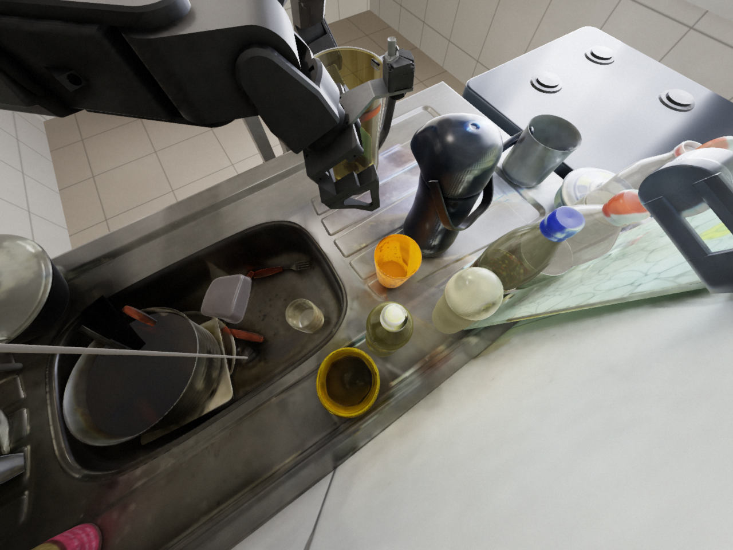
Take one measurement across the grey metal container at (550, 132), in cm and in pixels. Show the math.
Physical size ≈ 11.5 cm
Endpoints: (521, 131), (556, 168)
Size in the image = sqrt((556 - 521)^2 + (168 - 131)^2) = 51 px
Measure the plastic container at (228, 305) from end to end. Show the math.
Physical size ≈ 11.3 cm
Endpoints: (220, 318), (233, 275)
Size in the image = sqrt((233 - 220)^2 + (318 - 275)^2) = 45 px
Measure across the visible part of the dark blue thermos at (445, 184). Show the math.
Physical size ≈ 12.9 cm
Endpoints: (418, 182), (493, 188)
Size in the image = sqrt((493 - 418)^2 + (188 - 182)^2) = 75 px
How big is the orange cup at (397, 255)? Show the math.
Physical size ≈ 9.1 cm
Endpoints: (376, 274), (415, 241)
Size in the image = sqrt((415 - 376)^2 + (274 - 241)^2) = 51 px
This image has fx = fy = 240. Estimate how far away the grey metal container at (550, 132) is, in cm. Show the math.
Distance = focal length * physical size / size in the image = 240 * 11.5 / 51 = 54.1 cm
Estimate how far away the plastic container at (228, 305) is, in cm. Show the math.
Distance = focal length * physical size / size in the image = 240 * 11.3 / 45 = 60.3 cm
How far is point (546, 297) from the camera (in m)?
0.315
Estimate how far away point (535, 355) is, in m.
0.234
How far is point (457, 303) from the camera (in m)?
0.324
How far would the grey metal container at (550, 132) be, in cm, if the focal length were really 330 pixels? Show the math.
Distance = focal length * physical size / size in the image = 330 * 11.5 / 51 = 74.4 cm
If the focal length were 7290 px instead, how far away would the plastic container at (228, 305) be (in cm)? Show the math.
Distance = focal length * physical size / size in the image = 7290 * 11.3 / 45 = 1830.6 cm
